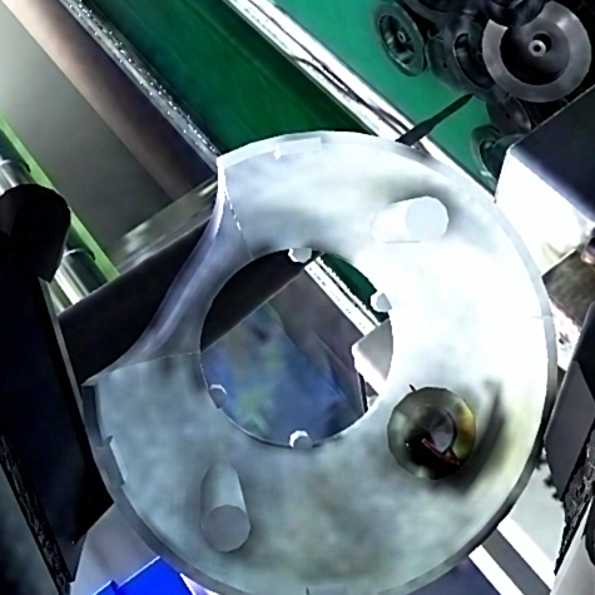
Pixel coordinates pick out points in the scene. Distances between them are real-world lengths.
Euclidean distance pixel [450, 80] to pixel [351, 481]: 259 millimeters
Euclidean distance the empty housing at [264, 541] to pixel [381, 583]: 22 millimeters
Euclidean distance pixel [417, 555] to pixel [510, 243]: 55 millimeters
